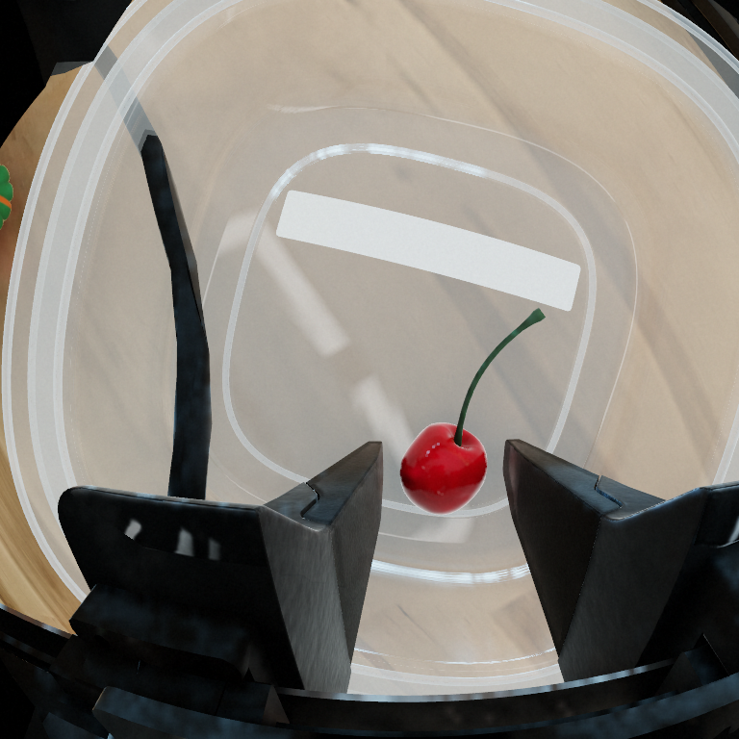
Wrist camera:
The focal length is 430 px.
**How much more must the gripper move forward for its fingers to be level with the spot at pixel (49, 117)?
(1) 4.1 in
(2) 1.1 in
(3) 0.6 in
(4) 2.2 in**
(2) 1.1 in

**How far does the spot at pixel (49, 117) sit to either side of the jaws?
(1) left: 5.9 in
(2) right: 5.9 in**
(1) left: 5.9 in

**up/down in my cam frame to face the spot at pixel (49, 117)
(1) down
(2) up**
(2) up

